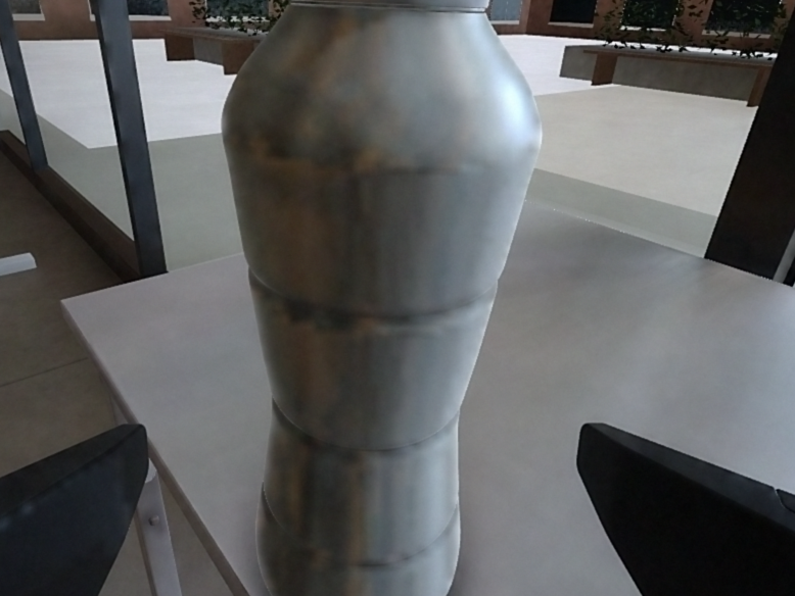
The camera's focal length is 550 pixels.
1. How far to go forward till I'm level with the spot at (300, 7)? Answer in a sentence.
Projected onto the approach axis, the distance from the fingertips to the spot at (300, 7) comes to 7 millimeters.
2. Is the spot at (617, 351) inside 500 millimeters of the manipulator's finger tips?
yes
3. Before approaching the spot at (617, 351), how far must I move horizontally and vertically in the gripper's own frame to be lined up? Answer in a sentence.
To center the spot at (617, 351) on the tool axis, the gripper moves 146 millimeters to the right and 44 millimeters down.
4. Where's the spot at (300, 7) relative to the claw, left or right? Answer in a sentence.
For alignment with the spot at (300, 7), the direction of travel is left.
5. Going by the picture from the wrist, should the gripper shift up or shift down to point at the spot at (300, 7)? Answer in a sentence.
In the wrist camera frame, the gripper points at the spot at (300, 7) by going up.
